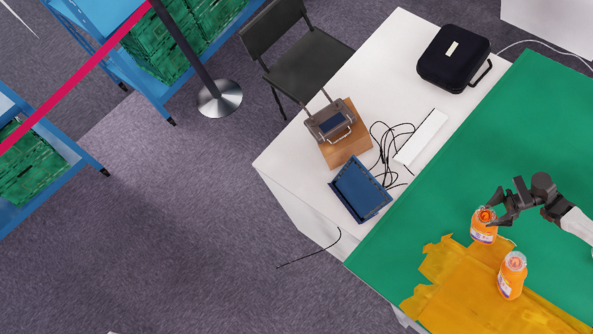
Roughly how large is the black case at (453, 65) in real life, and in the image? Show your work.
Physical span: about 28.0 cm
Endpoints: (442, 88), (471, 31)
Span in the image = sqrt((471 - 442)^2 + (88 - 31)^2) = 64 px
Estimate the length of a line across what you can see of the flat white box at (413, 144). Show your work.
Physical span: about 27.9 cm
Endpoints: (399, 162), (441, 112)
Span in the image = sqrt((441 - 399)^2 + (162 - 112)^2) = 65 px
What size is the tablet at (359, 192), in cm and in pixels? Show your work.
Physical span: about 22.8 cm
Endpoints: (340, 171), (378, 213)
Span in the image = sqrt((378 - 340)^2 + (213 - 171)^2) = 57 px
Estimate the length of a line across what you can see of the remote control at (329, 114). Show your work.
Physical span: about 18.6 cm
Endpoints: (307, 129), (345, 104)
Span in the image = sqrt((345 - 307)^2 + (129 - 104)^2) = 45 px
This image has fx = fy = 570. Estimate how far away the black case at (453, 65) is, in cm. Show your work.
Distance = focal length * physical span / span in the image = 570 * 28.0 / 64 = 249.4 cm
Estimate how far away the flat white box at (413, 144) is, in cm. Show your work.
Distance = focal length * physical span / span in the image = 570 * 27.9 / 65 = 244.7 cm
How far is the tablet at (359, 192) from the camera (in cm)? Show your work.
Distance = focal length * physical span / span in the image = 570 * 22.8 / 57 = 228.0 cm
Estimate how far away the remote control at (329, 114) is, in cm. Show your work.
Distance = focal length * physical span / span in the image = 570 * 18.6 / 45 = 235.6 cm
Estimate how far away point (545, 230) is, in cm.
202.6
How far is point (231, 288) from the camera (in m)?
2.98
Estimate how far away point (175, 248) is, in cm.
315.5
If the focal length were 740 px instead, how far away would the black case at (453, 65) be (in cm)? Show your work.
Distance = focal length * physical span / span in the image = 740 * 28.0 / 64 = 323.8 cm
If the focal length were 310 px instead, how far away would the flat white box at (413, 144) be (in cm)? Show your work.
Distance = focal length * physical span / span in the image = 310 * 27.9 / 65 = 133.1 cm
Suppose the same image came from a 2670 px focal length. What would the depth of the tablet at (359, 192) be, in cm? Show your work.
Distance = focal length * physical span / span in the image = 2670 * 22.8 / 57 = 1068.0 cm
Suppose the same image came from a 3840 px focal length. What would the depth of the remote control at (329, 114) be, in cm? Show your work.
Distance = focal length * physical span / span in the image = 3840 * 18.6 / 45 = 1587.2 cm
